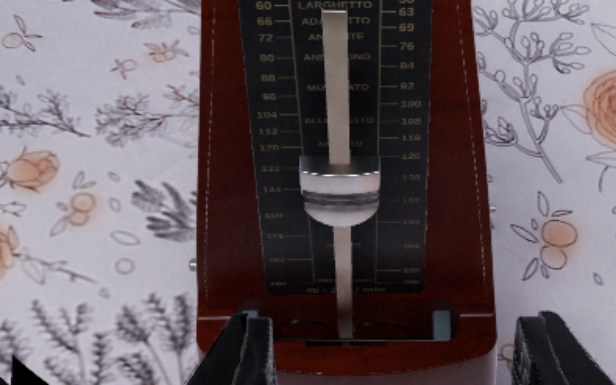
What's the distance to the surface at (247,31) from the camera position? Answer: 15.5 cm.
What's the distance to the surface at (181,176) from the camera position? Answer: 33.2 cm.
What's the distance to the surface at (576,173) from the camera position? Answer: 32.3 cm.
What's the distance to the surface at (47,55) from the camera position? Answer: 36.4 cm.
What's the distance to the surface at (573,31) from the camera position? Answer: 35.6 cm.
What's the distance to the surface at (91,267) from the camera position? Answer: 31.6 cm.
